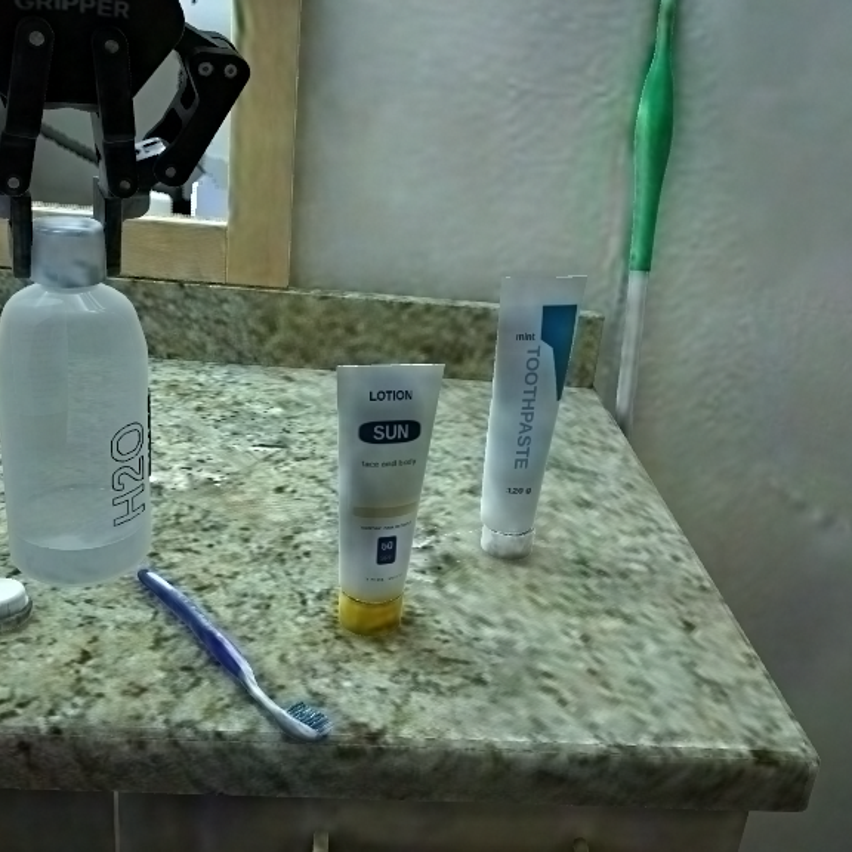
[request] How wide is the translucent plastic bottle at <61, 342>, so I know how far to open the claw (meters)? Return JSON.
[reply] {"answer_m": 0.062}
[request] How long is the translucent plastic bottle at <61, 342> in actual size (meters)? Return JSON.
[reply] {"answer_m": 0.133}
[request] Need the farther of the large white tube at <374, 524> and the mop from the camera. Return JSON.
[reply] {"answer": "mop"}
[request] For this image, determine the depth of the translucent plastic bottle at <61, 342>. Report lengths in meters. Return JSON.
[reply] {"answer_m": 0.402}
